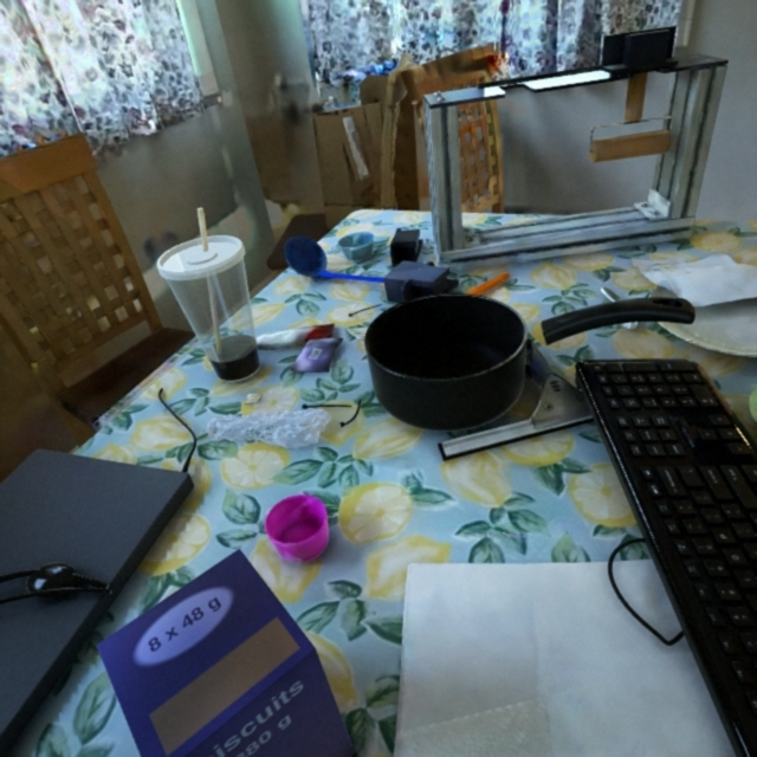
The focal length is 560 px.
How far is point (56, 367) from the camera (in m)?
1.364
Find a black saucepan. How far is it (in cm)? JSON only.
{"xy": [420, 380], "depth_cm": 58.5}
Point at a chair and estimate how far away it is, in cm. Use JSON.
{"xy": [60, 166], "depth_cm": 134.1}
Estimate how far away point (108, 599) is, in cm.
50.6
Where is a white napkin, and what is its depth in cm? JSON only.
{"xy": [736, 284], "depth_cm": 74.9}
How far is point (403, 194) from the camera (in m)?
2.026
